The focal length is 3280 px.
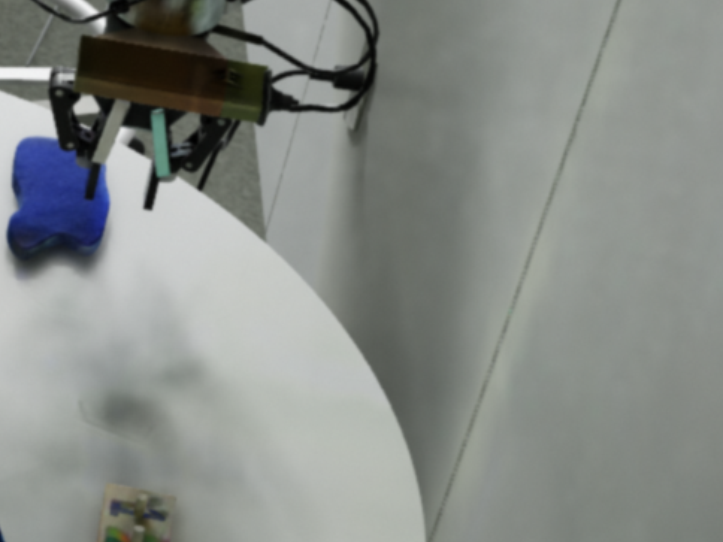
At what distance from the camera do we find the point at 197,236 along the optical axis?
2505 millimetres

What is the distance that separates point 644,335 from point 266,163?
1.725 meters

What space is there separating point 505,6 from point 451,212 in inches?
9.15

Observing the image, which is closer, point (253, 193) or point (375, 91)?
point (375, 91)

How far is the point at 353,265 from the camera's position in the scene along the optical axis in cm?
370.9

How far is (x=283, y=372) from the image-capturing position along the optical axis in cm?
240.8

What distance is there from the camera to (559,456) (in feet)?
9.234

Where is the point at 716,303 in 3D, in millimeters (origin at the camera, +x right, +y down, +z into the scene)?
(266, 25, 2457)

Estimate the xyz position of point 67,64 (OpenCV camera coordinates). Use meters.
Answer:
(-0.396, -0.278, 4.432)

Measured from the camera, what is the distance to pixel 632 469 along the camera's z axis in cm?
260.9

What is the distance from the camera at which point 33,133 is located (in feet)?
8.385

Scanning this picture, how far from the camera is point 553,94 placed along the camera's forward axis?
2971mm

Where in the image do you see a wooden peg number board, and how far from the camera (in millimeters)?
(133, 515), 2239 millimeters

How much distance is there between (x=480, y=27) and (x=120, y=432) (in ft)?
3.449

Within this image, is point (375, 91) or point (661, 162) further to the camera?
point (375, 91)

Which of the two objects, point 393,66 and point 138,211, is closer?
point 138,211

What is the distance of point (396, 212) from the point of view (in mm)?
3529

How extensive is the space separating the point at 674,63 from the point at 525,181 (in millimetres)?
422
